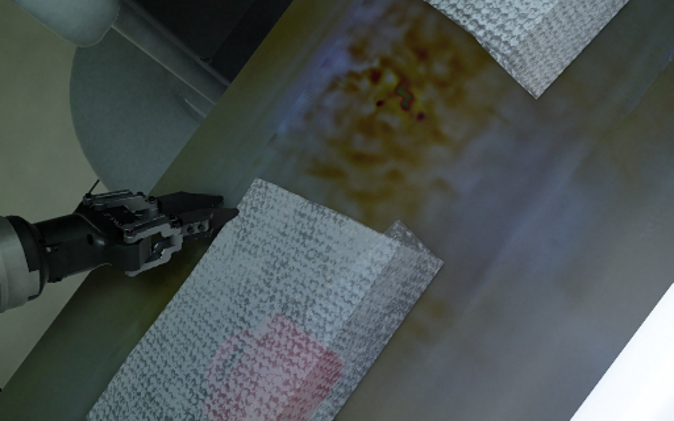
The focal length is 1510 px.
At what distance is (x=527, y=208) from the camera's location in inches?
48.96

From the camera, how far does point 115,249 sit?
47.74 inches

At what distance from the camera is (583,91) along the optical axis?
1.251 meters

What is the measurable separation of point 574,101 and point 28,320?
1.163 m

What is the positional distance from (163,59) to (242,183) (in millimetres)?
197

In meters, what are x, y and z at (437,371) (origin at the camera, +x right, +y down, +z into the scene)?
(0.082, 0.132, 1.236)

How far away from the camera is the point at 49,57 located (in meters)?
2.273

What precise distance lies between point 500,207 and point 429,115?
103 millimetres

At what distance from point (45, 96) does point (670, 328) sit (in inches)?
83.82

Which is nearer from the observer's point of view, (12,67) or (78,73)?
(78,73)

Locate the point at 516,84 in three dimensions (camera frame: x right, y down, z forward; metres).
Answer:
(0.151, -0.105, 1.269)

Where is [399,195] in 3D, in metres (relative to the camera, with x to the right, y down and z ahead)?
(0.053, -0.013, 1.278)

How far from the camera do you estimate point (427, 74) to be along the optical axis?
129.5 centimetres

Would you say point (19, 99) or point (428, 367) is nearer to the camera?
point (428, 367)

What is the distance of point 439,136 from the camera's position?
1.279m

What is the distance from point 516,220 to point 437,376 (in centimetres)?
14.4

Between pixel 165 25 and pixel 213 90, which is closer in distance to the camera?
pixel 165 25

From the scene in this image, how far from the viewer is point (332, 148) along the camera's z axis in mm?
1306

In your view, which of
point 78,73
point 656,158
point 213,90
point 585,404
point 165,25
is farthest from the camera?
point 78,73

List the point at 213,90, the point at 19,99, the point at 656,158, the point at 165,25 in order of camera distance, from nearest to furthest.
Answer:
the point at 656,158, the point at 165,25, the point at 213,90, the point at 19,99

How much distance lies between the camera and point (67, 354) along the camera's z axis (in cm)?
133.7

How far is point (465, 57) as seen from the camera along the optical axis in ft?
4.225

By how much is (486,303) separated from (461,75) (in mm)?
197
